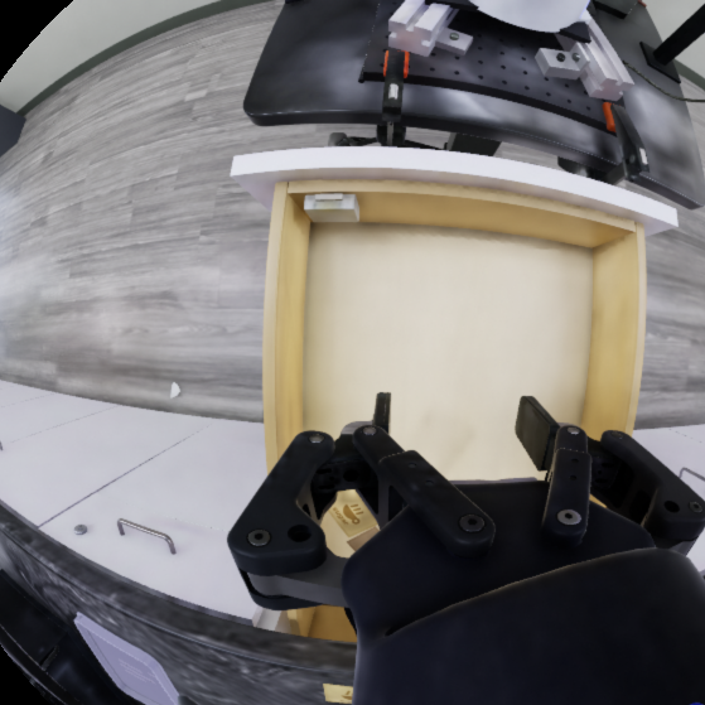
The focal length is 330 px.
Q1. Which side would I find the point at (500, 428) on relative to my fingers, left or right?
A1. Right, as far as I can tell.

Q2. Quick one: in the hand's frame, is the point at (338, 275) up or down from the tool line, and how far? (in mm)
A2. Go 56 mm up.

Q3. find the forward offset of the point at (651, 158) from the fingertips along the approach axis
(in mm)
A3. 187 mm ahead.

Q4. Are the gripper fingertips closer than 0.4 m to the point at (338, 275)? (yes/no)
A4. yes

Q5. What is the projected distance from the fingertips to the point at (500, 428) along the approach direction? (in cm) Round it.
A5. That'd be 15 cm.

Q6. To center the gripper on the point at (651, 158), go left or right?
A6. Hmm, right.

